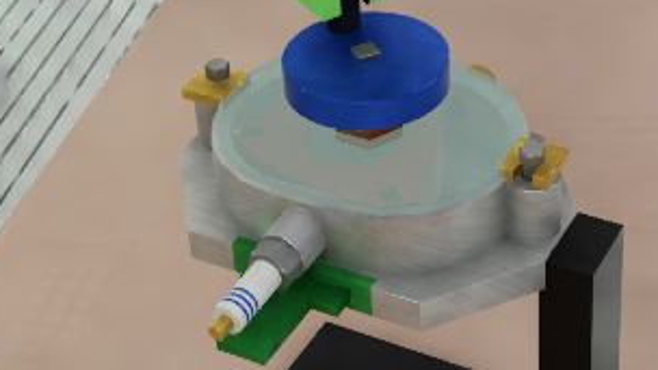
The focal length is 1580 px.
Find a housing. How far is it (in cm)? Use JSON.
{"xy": [336, 228], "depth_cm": 57.6}
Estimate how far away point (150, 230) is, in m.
0.872
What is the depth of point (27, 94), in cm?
120.9
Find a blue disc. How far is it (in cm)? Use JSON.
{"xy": [379, 104], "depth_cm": 57.5}
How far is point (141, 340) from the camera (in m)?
0.797
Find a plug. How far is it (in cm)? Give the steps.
Pixel: (275, 278)
Edge pixels: (214, 339), (287, 248)
Size in pixels = sqrt((287 - 214)^2 + (339 - 248)^2) = 117 px
Physical size: about 4.3 cm
Depth = focal length * physical size / size in pixels = 1580 * 4.3 / 117 = 58.1 cm
